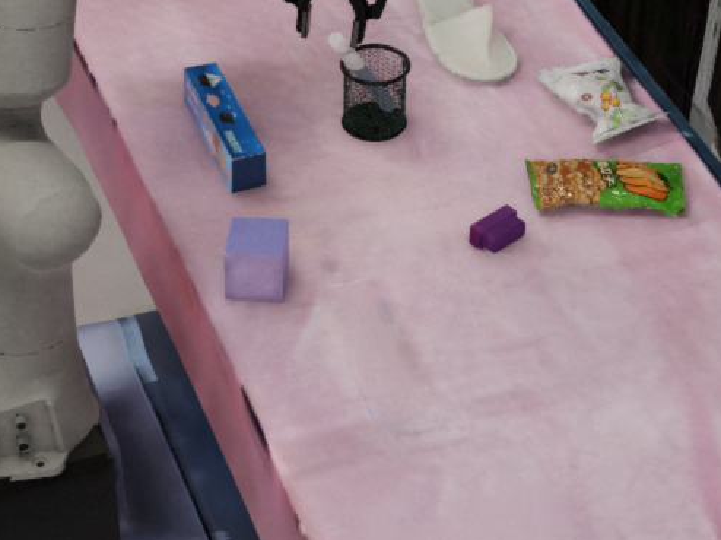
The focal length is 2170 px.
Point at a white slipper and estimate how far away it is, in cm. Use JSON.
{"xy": [482, 57], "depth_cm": 293.6}
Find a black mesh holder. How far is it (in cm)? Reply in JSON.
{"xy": [358, 120], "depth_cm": 284.1}
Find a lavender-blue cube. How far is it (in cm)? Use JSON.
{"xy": [250, 250], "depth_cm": 251.9}
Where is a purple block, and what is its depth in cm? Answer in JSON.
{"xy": [502, 231], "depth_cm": 263.5}
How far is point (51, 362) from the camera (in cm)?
225.7
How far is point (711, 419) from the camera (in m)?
2.430
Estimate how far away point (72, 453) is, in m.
2.316
